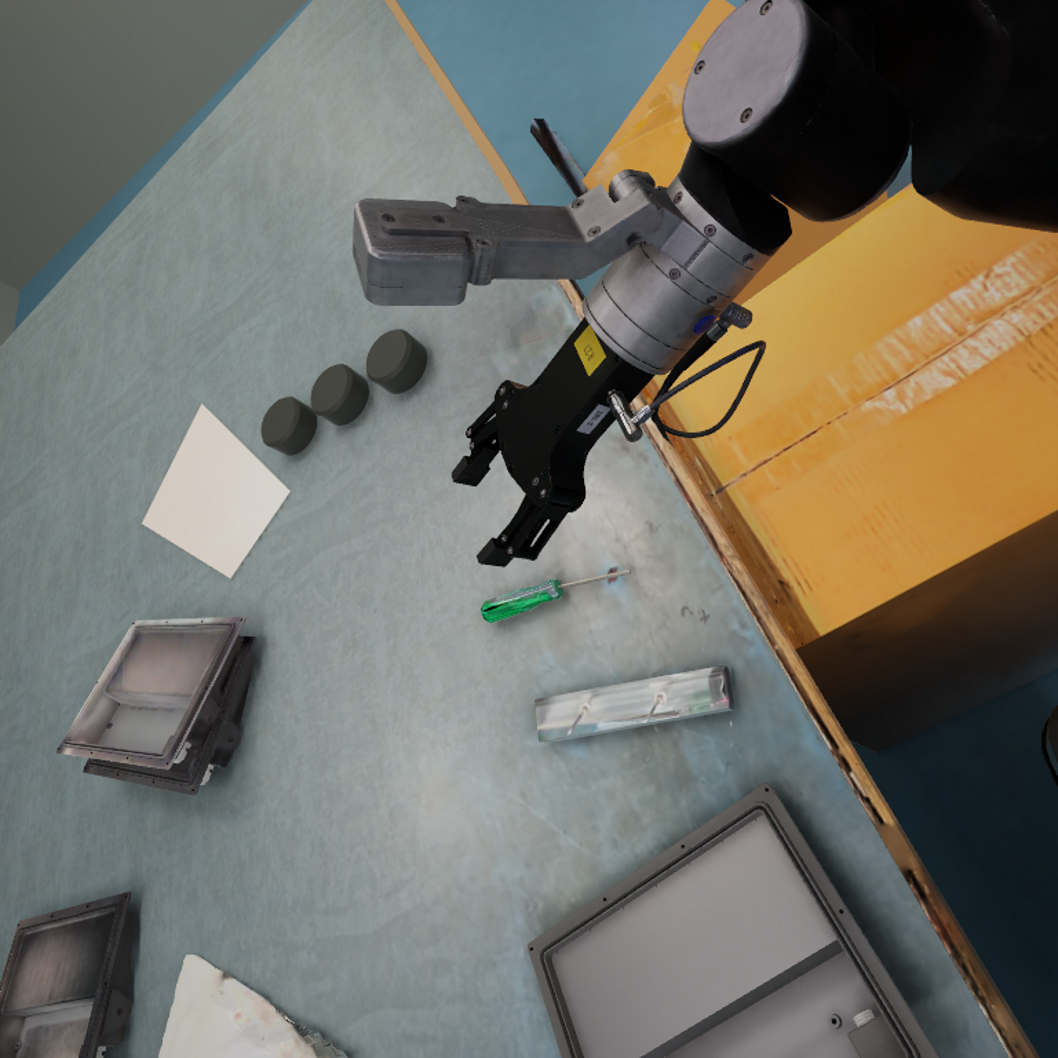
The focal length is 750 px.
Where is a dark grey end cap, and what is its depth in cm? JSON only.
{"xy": [340, 402], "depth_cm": 86.0}
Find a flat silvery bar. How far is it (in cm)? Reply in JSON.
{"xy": [661, 690], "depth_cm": 56.4}
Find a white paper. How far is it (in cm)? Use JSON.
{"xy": [205, 491], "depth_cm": 100.8}
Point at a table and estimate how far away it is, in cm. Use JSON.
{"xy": [1004, 1014], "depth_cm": 41.4}
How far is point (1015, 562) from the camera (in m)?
0.602
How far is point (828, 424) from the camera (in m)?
0.643
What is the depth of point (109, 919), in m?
0.813
